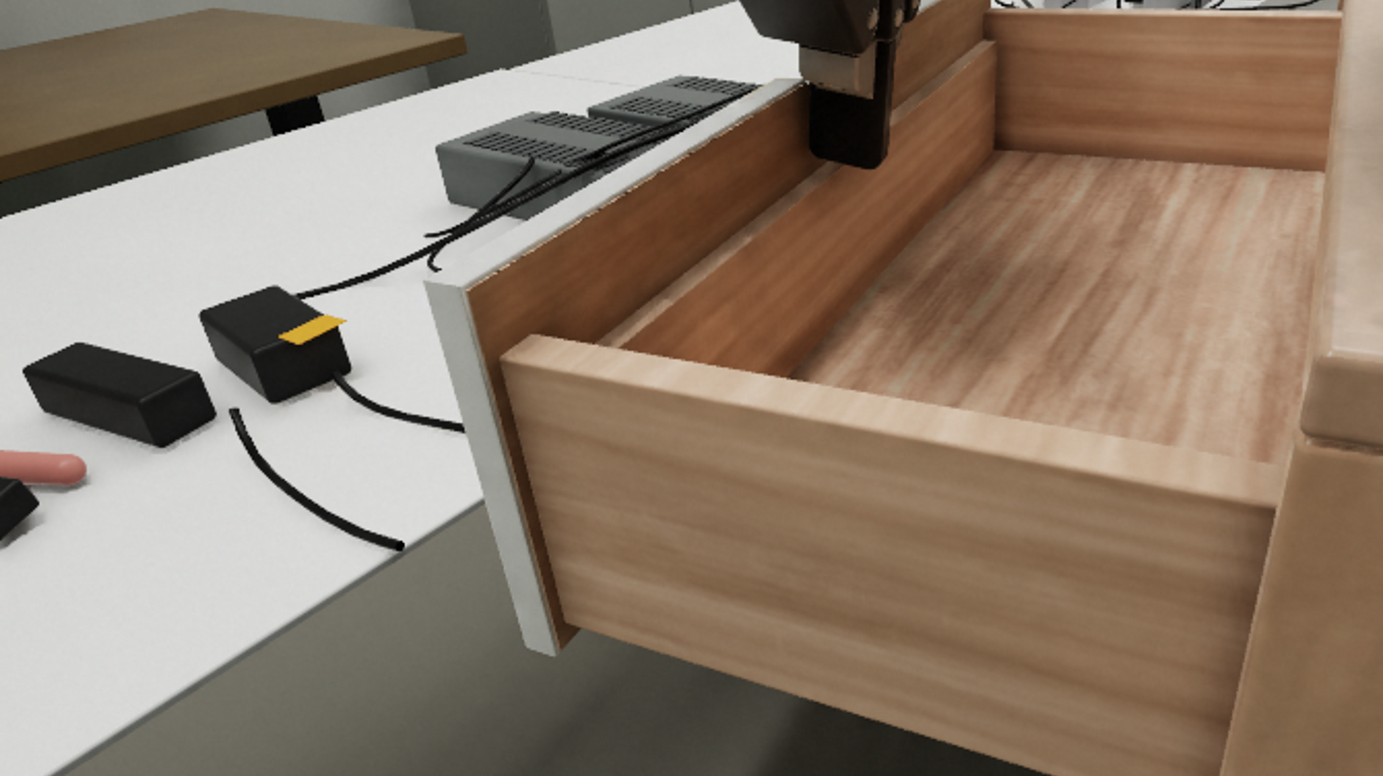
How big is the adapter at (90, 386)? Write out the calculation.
Physical size: about 10.9 cm
Endpoints: (22, 369), (214, 418)
Apparent size = sqrt((214 - 22)^2 + (418 - 369)^2) = 198 px
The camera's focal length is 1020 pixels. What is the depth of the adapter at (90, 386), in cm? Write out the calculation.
Distance from the camera = focal length * physical size / apparent size = 1020 * 10.9 / 198 = 56.2 cm
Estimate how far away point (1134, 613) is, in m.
0.15
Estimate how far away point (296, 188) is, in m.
0.88
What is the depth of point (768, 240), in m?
0.26
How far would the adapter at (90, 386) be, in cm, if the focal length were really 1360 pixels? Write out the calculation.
Distance from the camera = focal length * physical size / apparent size = 1360 * 10.9 / 198 = 74.9 cm
